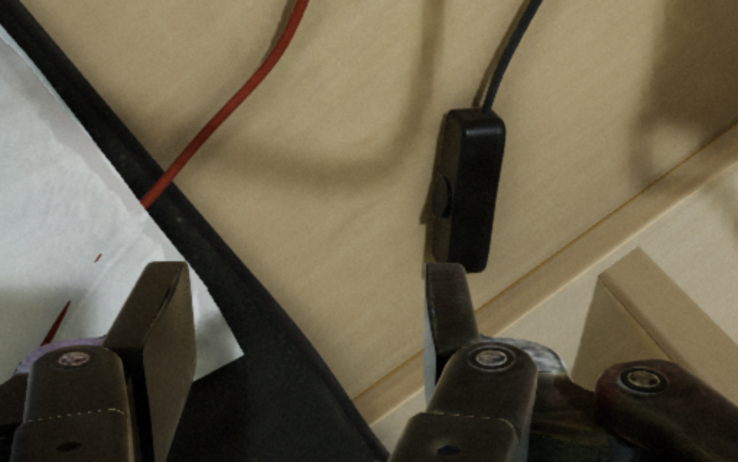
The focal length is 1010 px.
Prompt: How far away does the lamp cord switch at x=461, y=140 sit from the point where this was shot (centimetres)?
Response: 32.7 centimetres

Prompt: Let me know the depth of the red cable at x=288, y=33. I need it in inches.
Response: 11.7 inches

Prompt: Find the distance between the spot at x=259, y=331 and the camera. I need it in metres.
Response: 0.357 metres

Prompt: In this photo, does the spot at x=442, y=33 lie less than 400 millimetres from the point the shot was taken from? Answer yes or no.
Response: yes

